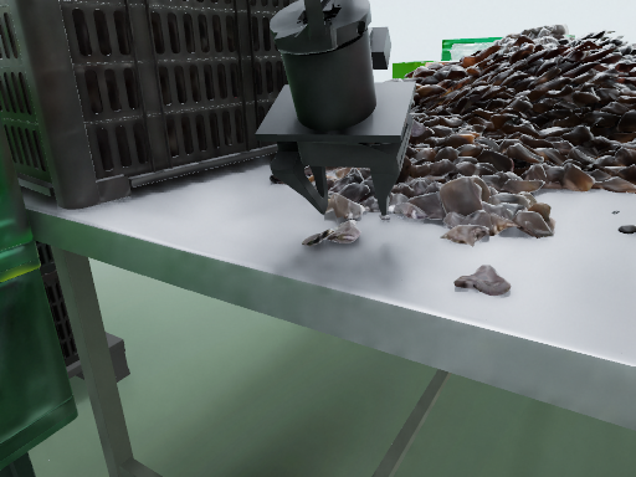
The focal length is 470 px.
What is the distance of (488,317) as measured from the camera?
11.18 inches

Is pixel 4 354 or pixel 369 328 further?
pixel 4 354

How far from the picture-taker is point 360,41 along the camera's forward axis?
11.18 inches

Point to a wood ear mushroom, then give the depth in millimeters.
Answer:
(343, 234), 398 millimeters

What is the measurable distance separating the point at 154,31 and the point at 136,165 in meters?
0.16

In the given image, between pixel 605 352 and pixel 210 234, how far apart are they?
0.32 metres

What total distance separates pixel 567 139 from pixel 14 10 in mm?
641

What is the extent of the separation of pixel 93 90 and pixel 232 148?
0.20m

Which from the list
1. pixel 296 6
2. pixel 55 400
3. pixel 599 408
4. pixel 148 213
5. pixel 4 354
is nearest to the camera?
pixel 599 408

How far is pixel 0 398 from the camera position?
1.764 ft

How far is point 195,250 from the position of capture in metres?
0.40

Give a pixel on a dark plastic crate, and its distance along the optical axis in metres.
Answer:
[78, 149], 0.495 metres

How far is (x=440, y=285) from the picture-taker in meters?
0.33

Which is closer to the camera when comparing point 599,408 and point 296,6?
point 599,408

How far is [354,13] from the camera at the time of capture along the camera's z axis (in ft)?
0.92

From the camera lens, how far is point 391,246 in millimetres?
392

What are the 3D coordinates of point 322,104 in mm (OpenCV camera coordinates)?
(3, -85, 303)

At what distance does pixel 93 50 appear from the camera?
49.5 centimetres

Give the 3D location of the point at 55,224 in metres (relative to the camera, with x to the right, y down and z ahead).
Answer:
(-0.278, -0.015, 0.500)
